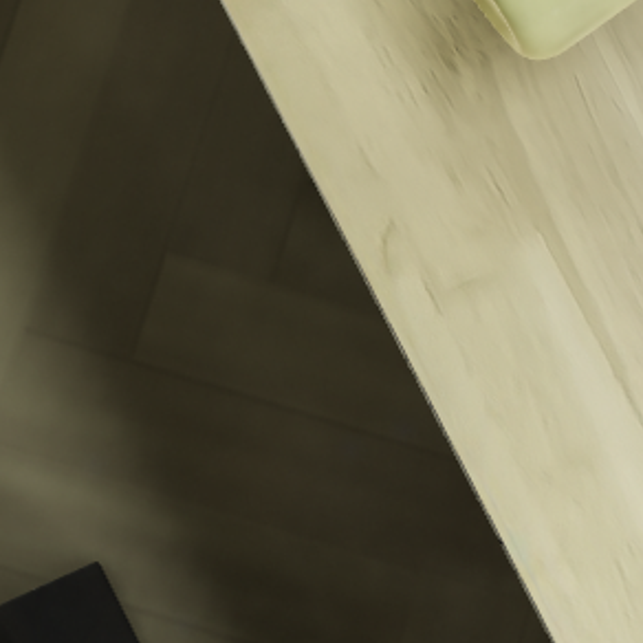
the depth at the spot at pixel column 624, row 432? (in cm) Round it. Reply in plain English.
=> Roughly 65 centimeters.
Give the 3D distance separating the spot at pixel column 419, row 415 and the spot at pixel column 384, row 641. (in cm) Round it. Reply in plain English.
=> Somewhere around 18 centimeters.
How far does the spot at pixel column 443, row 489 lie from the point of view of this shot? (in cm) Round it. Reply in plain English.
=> Depth: 134 centimeters.
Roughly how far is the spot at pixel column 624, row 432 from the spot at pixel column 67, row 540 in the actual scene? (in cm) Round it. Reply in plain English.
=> I get 78 centimeters.
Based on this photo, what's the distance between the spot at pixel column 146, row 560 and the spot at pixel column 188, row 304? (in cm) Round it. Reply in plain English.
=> approx 21 centimeters
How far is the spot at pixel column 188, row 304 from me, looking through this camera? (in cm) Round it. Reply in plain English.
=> Maybe 136 centimeters.
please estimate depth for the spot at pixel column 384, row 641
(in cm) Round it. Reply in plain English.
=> 133 centimeters or so.
